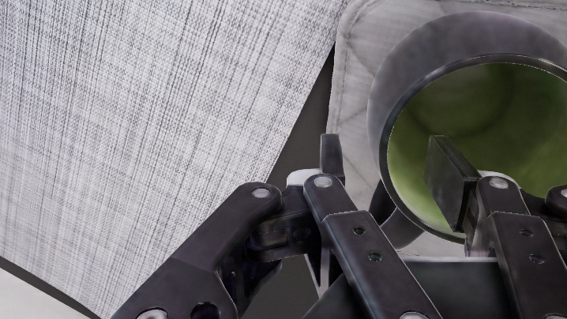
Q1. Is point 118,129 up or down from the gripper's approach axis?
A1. down

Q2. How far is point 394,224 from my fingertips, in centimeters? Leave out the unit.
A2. 5.6

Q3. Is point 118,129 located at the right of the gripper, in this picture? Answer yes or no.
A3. No

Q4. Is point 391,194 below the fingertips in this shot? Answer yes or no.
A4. Yes

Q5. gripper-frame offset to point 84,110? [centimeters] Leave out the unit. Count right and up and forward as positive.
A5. -22.0, -4.5, 17.3

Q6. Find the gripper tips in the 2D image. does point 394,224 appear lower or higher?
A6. Lower

